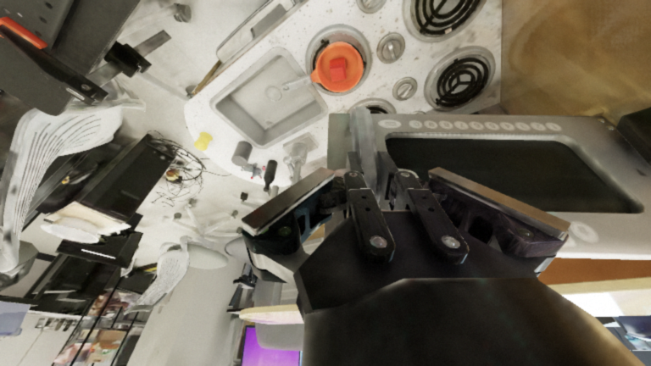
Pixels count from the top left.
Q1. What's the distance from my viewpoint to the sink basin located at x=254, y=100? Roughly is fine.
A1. ~23 in

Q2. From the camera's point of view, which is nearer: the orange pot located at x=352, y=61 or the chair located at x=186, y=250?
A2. the orange pot

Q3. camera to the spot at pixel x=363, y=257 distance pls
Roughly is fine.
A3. ~3 in

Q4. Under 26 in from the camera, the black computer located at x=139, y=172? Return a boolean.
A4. false

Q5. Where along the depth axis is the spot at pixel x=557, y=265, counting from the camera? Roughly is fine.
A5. ~11 in

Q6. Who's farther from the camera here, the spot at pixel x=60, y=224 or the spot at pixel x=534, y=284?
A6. the spot at pixel x=60, y=224

